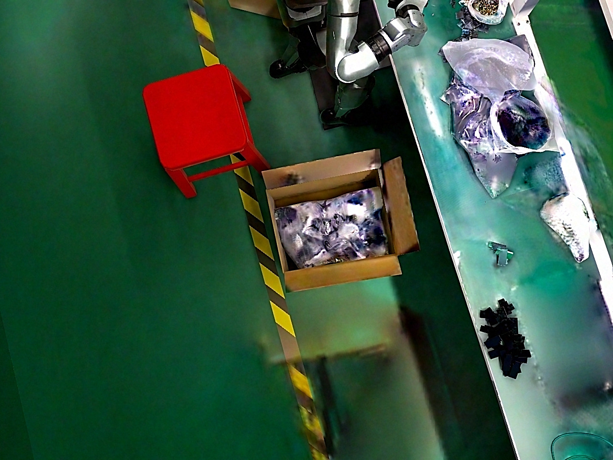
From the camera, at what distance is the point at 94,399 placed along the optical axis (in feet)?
7.550

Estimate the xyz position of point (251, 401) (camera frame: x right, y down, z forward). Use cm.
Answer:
(-20.4, 63.3, 227.1)

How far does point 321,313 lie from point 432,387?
48.4cm

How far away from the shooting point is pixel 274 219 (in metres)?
2.134

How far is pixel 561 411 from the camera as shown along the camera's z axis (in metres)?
1.522

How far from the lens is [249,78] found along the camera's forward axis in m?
2.383

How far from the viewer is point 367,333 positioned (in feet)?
7.455

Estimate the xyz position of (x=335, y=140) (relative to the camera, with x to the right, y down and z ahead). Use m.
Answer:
(0.110, -0.340, 2.344)

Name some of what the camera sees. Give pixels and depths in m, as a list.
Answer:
- white bag (572,223): 1.522 m
- cardboard box (401,220): 2.017 m

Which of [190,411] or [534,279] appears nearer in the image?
[534,279]

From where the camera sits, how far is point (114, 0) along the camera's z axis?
2.441m

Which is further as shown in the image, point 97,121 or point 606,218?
point 97,121

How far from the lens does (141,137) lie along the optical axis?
238.4 centimetres

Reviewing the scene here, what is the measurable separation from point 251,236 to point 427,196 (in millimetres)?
679

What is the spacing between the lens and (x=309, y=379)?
2.268 metres

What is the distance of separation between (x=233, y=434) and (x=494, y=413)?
95.3 centimetres

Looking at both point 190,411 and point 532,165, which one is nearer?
point 532,165

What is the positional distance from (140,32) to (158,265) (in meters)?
0.922
